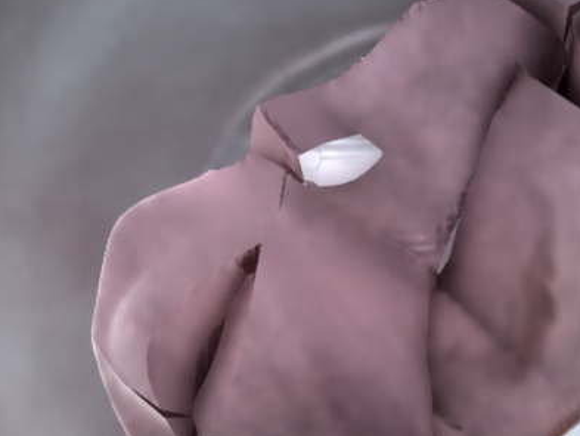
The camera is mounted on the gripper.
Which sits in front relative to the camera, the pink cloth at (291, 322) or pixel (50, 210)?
the pink cloth at (291, 322)

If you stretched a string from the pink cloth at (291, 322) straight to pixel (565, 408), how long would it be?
54 millimeters

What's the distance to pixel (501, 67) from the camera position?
154 millimeters

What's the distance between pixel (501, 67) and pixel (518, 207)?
25 millimeters

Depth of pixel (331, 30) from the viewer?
219 millimeters

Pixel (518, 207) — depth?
152 millimeters

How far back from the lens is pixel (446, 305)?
166 millimeters

